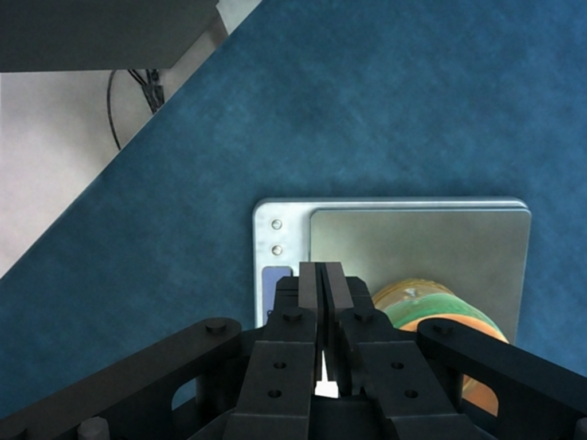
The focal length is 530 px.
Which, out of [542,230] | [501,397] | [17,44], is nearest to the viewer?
[501,397]

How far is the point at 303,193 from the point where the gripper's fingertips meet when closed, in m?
0.082

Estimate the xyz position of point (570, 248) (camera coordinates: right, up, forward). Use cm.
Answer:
(13.2, -1.4, 25.3)

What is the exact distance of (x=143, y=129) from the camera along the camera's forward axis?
23.4 cm

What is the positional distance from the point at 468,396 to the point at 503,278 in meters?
0.056

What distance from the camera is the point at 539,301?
0.854 feet

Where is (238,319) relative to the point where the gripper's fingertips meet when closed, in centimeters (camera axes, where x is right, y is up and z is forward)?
(-3.6, -2.4, 9.0)

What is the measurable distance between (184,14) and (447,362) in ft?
2.148

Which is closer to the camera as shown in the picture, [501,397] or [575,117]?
[501,397]

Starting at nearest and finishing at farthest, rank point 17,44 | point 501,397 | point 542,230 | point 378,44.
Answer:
point 501,397
point 378,44
point 542,230
point 17,44

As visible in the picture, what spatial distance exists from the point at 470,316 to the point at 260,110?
121 mm

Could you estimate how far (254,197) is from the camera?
24.2 centimetres

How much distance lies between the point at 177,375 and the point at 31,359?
0.191 meters

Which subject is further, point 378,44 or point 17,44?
point 17,44

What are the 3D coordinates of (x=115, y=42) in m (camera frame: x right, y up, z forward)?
(-0.177, 0.177, 0.526)

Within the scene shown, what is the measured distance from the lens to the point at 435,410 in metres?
0.087

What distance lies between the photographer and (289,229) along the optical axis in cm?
23.7

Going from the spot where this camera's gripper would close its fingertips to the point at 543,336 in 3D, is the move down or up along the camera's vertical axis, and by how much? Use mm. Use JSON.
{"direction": "down", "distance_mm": 34}

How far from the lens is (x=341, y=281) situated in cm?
15.5

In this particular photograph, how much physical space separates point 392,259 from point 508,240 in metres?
0.051

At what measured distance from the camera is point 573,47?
8.93 inches

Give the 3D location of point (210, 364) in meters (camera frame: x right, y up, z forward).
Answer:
(-0.018, -0.032, 0.116)

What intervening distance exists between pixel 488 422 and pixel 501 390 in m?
0.019

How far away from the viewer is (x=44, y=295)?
0.254 meters

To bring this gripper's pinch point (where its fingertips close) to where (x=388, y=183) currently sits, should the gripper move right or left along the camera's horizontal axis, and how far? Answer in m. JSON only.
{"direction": "right", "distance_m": 0.035}

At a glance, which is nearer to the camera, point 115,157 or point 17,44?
point 115,157

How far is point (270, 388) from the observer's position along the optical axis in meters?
0.093
